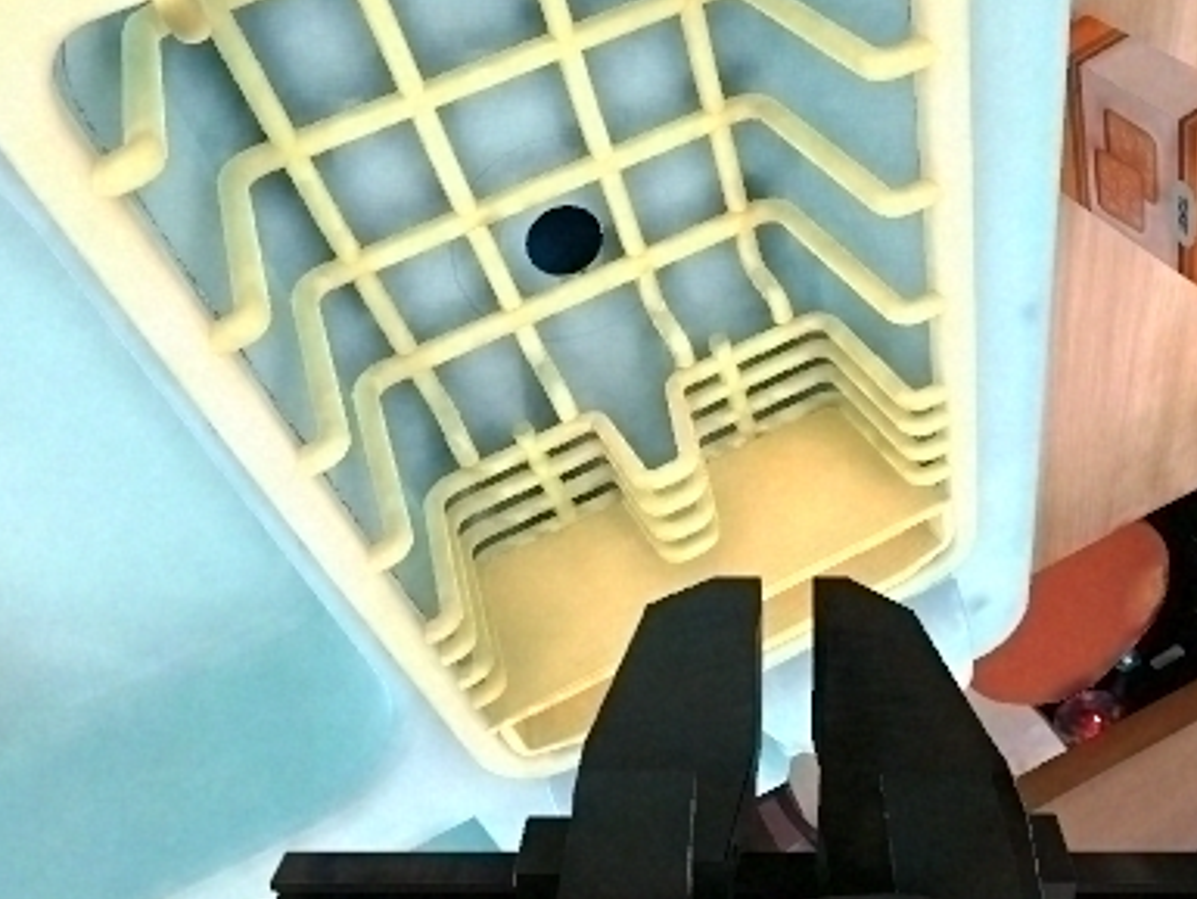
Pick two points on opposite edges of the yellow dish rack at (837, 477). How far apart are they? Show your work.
Real span ≈ 14.1 cm
Edge pixels: (150, 342), (976, 342)
Span in pixels = 976 - 150 = 826 px
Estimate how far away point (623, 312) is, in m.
0.24
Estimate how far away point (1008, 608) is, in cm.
29.6
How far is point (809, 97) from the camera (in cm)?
21.3
